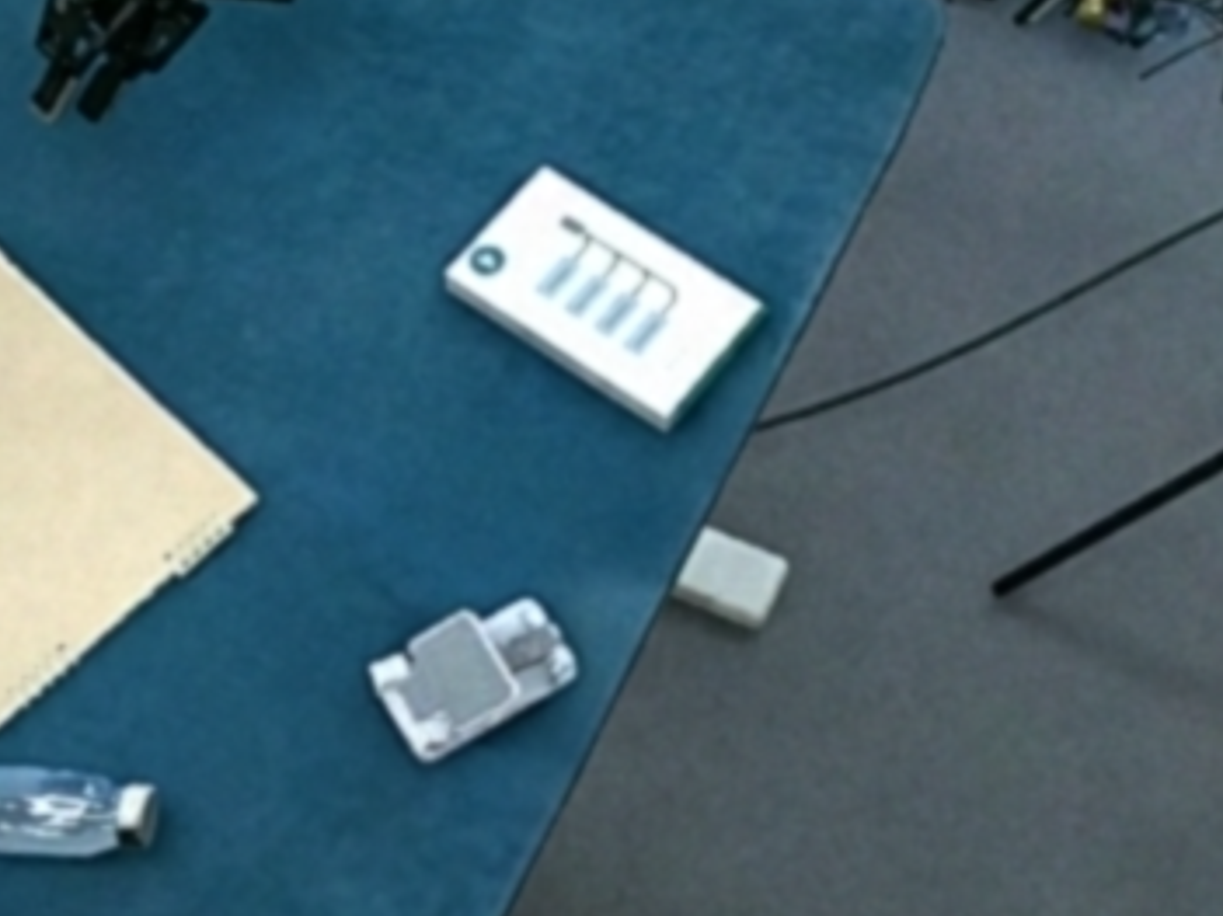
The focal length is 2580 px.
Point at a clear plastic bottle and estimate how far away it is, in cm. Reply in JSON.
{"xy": [29, 813], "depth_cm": 150.1}
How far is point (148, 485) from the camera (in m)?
1.673
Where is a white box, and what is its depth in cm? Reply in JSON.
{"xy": [566, 290], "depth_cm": 177.3}
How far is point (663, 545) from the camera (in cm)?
169.1
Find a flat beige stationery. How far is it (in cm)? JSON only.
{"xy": [19, 531], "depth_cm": 164.9}
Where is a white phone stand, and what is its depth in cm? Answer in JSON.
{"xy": [447, 694], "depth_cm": 157.8}
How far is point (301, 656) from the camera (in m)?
1.622
